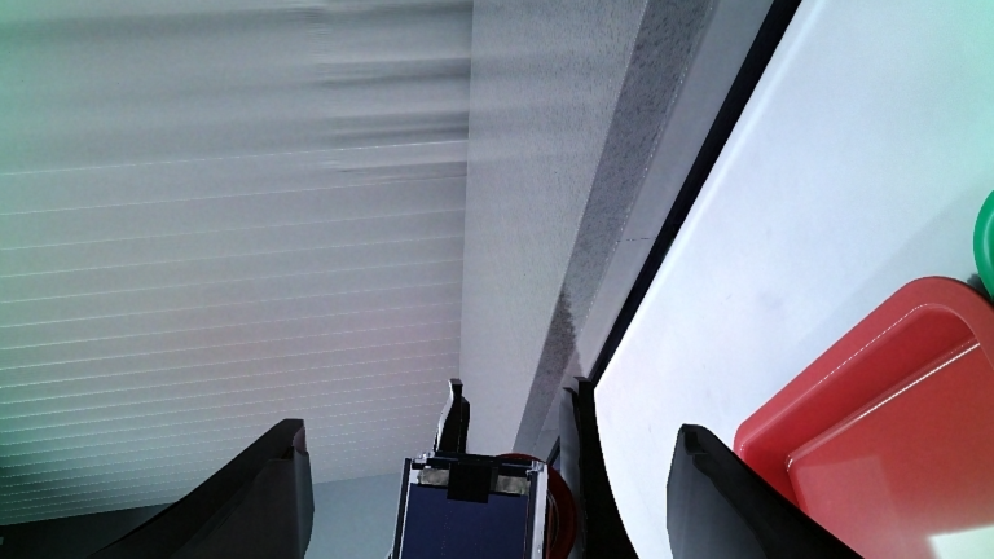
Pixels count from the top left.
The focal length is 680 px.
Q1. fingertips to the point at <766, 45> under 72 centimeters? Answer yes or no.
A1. Yes.

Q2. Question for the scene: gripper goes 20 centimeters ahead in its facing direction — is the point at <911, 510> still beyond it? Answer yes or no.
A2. No.

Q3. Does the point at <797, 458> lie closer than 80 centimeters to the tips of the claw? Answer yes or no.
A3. Yes.

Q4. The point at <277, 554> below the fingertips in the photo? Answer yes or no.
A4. Yes.

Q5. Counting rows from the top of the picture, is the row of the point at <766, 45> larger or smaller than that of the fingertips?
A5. The row number is smaller for the point at <766, 45>.

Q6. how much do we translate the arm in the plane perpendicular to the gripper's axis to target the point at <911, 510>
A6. 20.7 centimeters to the right and 15.6 centimeters down, then it's aligned.

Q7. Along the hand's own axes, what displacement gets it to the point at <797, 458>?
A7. Measured from the fingertips in the gripper's frame, the point at <797, 458> lies 19.4 centimeters to the right, 19.2 centimeters down and 26.6 centimeters forward.

